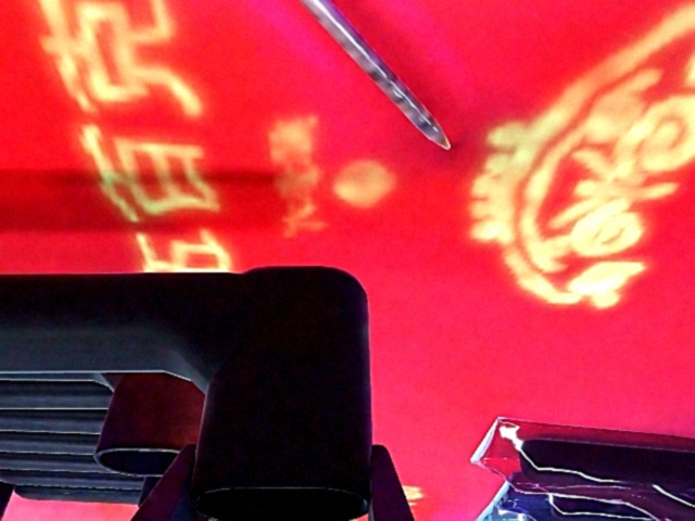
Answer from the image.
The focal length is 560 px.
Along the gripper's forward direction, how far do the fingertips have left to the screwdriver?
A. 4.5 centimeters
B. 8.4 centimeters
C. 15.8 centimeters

A

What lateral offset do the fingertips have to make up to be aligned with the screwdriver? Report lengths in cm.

right by 0.7 centimeters

